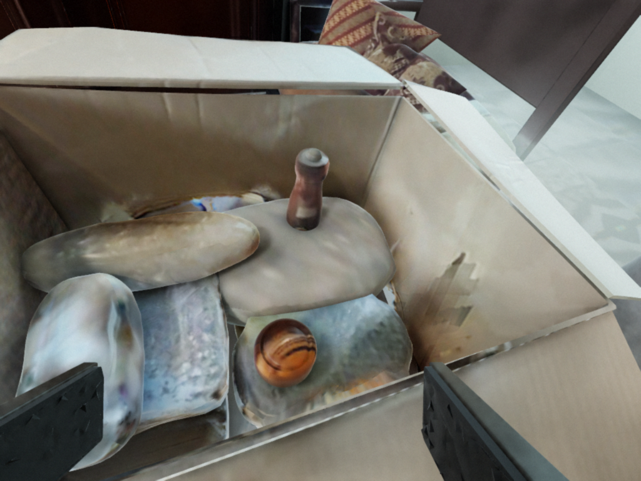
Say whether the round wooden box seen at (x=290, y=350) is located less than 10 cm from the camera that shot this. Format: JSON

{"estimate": false}

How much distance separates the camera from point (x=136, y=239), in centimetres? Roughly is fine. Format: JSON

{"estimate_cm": 31}

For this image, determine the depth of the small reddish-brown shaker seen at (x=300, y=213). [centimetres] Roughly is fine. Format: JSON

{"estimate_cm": 42}

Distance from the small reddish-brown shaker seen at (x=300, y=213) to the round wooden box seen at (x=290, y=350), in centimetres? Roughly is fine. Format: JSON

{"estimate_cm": 17}

